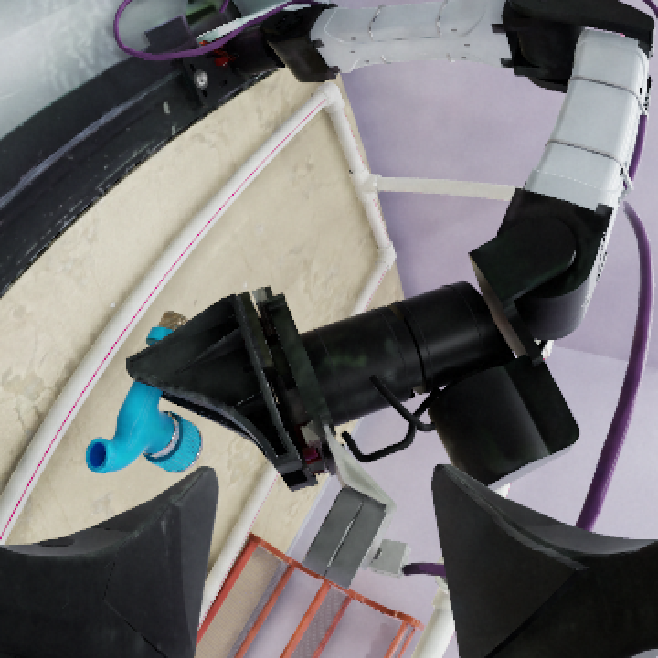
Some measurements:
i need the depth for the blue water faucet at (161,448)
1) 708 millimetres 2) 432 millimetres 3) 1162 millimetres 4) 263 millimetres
4)
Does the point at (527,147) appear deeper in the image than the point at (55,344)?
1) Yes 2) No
1)
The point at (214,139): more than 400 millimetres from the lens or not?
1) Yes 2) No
1)
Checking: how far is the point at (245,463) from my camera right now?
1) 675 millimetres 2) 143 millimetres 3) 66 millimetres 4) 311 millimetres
1)
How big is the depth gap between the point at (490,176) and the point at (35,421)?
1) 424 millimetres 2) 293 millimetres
1)
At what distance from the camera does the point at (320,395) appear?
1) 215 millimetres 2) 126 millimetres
1)
